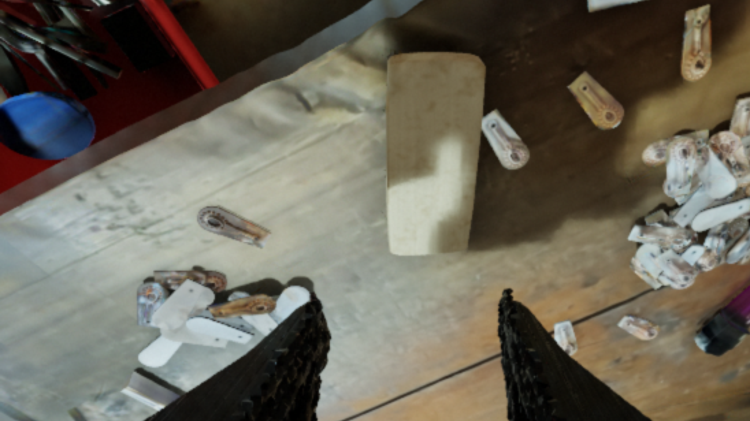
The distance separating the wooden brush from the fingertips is 2 in.
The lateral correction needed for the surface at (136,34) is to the left.
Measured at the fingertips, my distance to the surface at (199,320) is 5 in.
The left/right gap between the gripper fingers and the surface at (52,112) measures 9 in left.
